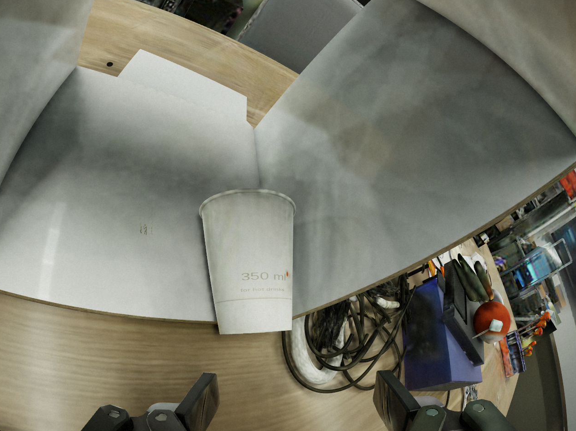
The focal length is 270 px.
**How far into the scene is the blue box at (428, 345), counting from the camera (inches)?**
The depth is 13.8in.

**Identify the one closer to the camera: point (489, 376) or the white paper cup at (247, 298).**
The white paper cup at (247, 298), by the look of it.

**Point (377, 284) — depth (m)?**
Point (377, 284) sits about 0.191m away.

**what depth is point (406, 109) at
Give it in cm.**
Estimated at 19.0cm.

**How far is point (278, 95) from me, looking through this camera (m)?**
Its depth is about 0.573m.

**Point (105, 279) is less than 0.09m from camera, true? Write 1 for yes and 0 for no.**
0

